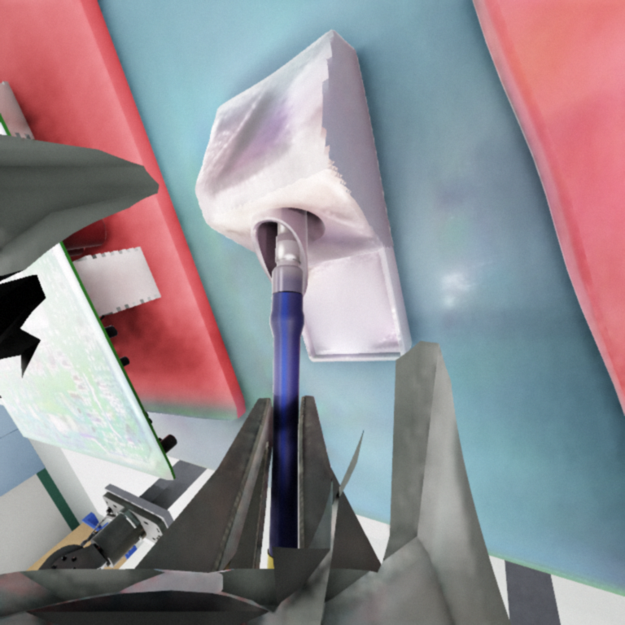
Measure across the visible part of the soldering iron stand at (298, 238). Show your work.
Real size ≈ 15.5 cm
Edge pixels: (268, 76), (321, 361)
Size in pixels = sqrt((321 - 268)^2 + (361 - 76)^2) = 290 px
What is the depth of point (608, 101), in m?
0.090
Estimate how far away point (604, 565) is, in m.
0.169
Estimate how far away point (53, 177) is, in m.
0.014
